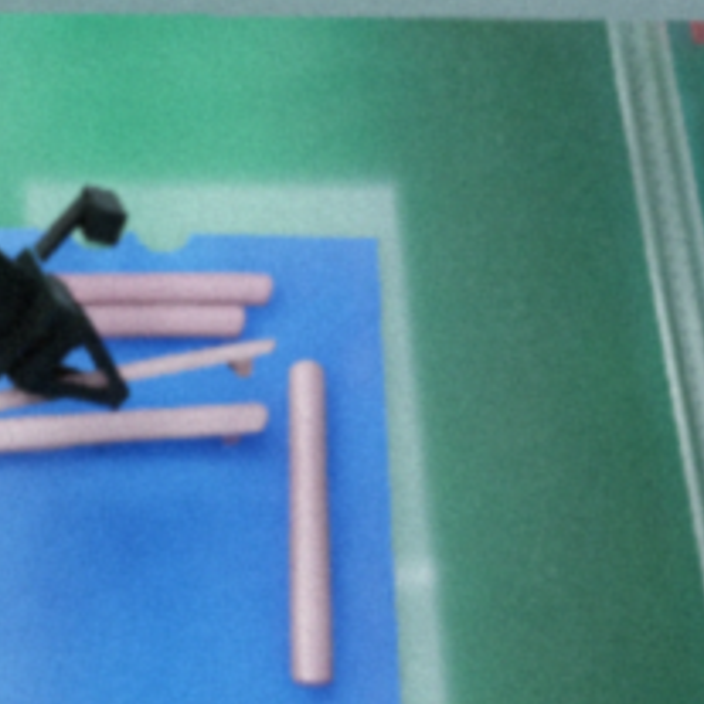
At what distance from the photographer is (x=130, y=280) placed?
2400 millimetres

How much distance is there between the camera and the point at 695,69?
261.7cm

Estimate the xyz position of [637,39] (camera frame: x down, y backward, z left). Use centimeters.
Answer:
(-25.2, -263.1, -23.0)

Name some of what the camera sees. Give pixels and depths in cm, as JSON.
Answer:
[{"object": "pink tube", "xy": [171, 290], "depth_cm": 240.1}]

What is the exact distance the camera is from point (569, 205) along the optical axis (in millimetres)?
2511

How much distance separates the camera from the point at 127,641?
221.9 cm

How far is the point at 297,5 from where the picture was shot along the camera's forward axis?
1.189 meters

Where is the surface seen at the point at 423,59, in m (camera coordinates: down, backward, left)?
(-0.232, -2.598, -0.057)

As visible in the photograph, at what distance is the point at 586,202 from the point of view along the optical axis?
99.00 inches

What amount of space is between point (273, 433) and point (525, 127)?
0.374 m

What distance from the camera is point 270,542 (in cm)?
228.0

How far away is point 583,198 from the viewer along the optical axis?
8.256ft
